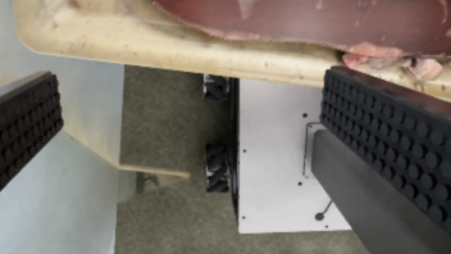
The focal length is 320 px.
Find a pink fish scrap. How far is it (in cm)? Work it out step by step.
Location: (427, 72)
Edge pixels: (344, 63), (441, 70)
Span in the image = sqrt((441 - 344)^2 + (70 - 63)^2) = 97 px
True span ≈ 7.9 cm
Depth = focal length * true span / span in the image = 320 * 7.9 / 97 = 26.1 cm
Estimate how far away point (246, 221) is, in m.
1.008
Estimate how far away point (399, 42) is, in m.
0.249
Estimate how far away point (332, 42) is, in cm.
24.9
